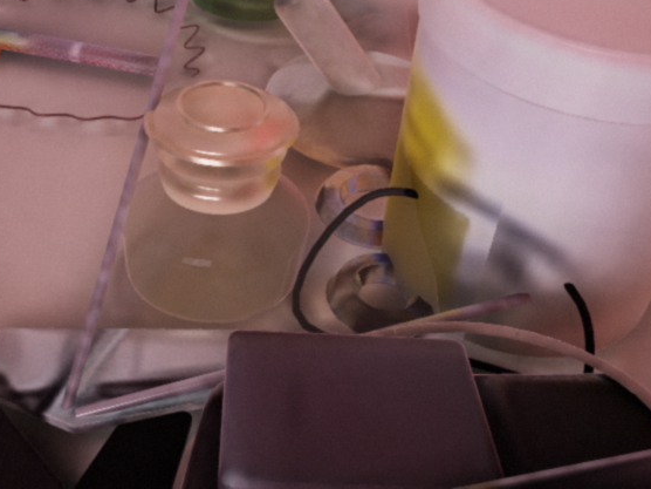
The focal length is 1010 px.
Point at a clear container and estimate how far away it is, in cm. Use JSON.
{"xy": [240, 243], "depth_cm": 34.9}
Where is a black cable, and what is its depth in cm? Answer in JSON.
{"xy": [588, 347], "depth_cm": 34.6}
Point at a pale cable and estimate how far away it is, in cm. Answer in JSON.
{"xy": [497, 331], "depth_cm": 32.2}
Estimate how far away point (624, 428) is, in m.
0.316
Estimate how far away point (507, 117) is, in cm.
31.5
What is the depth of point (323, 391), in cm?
28.6
